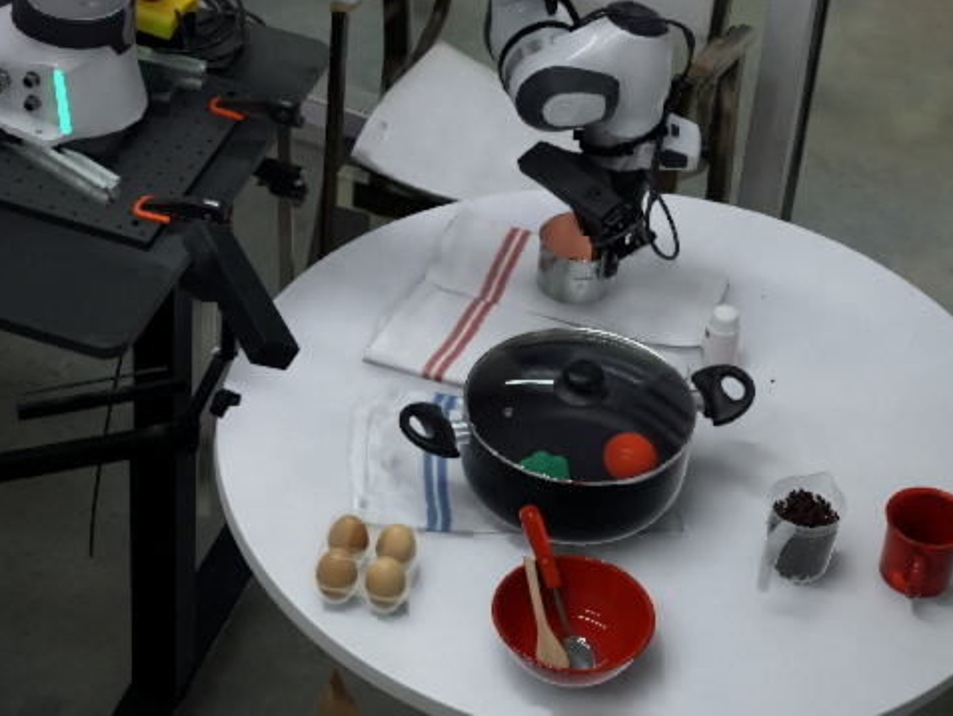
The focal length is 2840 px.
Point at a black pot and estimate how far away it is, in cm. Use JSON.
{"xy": [564, 507], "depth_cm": 288.7}
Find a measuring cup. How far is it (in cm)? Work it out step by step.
Pixel: (786, 551)
Endpoints: (797, 581), (810, 474)
Size in pixels = sqrt((810 - 797)^2 + (581 - 474)^2) = 108 px
Physical size ≈ 11.2 cm
Distance from the camera = focal length * physical size / size in pixels = 2840 * 11.2 / 108 = 294.5 cm
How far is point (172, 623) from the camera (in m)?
3.453
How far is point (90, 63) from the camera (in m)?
2.981
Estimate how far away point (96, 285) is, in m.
2.908
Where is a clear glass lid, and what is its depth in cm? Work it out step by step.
Pixel: (632, 405)
Endpoints: (464, 407), (695, 407)
Size in pixels = 695 - 464 = 231 px
Physical size ≈ 24.2 cm
Distance from the camera = focal length * physical size / size in pixels = 2840 * 24.2 / 231 = 297.5 cm
